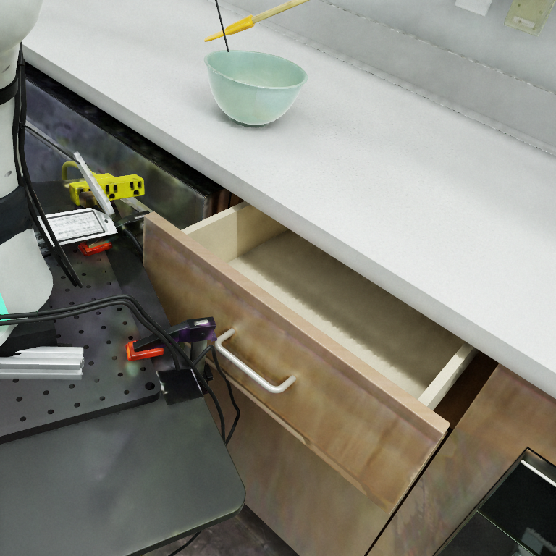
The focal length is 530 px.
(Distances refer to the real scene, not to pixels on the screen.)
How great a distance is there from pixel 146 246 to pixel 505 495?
570mm

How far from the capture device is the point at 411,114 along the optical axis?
3.505ft

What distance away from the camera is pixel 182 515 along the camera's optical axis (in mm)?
496

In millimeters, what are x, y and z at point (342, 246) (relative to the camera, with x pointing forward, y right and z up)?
(684, 83, 40)

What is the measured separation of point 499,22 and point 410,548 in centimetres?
98.0

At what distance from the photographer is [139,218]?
75.3 cm

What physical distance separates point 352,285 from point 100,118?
1.725ft

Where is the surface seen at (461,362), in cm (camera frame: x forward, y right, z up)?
(63.9, 22.0, -10.1)

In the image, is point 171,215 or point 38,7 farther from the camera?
point 171,215

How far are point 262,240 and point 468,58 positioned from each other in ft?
1.948

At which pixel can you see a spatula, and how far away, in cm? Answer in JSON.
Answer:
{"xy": [229, 30], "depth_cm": 73.7}

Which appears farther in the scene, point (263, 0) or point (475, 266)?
point (263, 0)

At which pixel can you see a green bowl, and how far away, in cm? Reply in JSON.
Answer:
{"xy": [266, 95], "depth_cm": 80.9}

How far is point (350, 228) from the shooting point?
707 mm

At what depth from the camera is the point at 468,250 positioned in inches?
28.30

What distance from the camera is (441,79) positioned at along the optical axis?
1.131 m

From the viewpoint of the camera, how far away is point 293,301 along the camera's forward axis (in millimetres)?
817

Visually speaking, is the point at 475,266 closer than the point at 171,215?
Yes

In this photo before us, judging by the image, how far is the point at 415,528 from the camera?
0.854m
